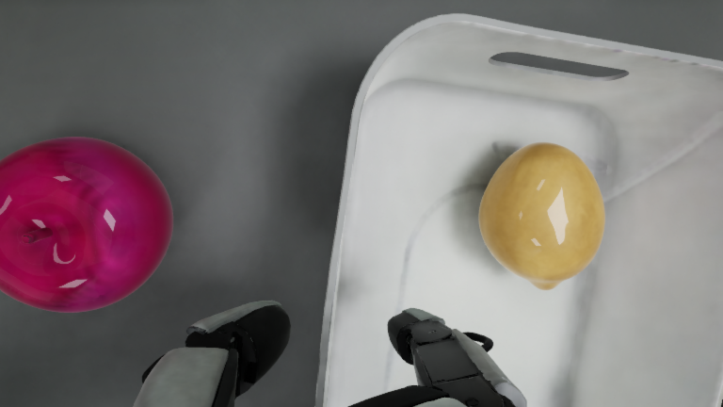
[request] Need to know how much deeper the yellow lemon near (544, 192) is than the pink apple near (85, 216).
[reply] Approx. 5 cm
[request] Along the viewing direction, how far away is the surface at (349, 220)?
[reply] Approx. 25 cm
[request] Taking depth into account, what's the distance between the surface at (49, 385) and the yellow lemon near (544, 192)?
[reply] Approx. 30 cm
